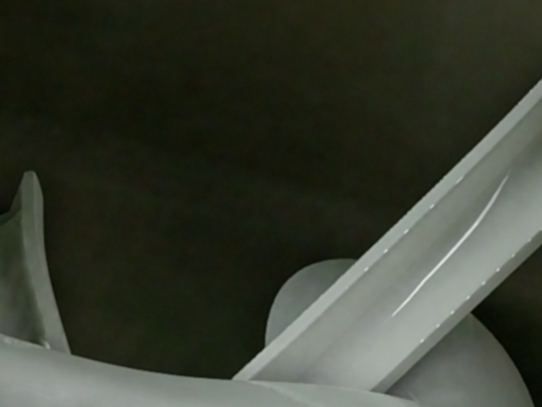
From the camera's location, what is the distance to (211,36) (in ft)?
1.577

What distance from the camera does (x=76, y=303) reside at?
49.4cm

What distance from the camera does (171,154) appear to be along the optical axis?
499 mm

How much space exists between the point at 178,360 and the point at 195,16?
1.76 inches

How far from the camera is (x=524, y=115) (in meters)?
0.457

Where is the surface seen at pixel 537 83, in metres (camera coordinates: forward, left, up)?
(0.469, -0.032, 0.015)

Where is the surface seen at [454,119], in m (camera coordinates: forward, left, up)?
(0.479, -0.023, 0.010)

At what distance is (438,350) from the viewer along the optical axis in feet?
1.506

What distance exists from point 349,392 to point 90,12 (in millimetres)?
70

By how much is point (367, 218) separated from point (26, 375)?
0.221 ft

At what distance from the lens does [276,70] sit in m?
0.482

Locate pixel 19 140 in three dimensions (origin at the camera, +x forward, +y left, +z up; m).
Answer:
(0.504, 0.033, 0.008)

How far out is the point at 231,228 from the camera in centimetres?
49.8

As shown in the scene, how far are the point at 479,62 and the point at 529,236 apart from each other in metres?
0.027

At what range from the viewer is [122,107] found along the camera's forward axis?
1.627 feet

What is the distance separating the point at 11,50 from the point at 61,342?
0.146 ft

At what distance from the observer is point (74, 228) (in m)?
0.499
